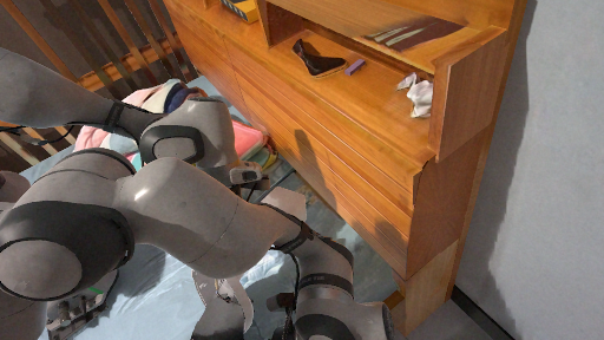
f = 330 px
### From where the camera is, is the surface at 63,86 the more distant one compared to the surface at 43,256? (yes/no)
Yes.

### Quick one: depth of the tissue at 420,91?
About 52.7 cm.

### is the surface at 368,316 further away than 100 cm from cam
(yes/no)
No.

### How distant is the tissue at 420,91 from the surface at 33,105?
About 60.4 cm.

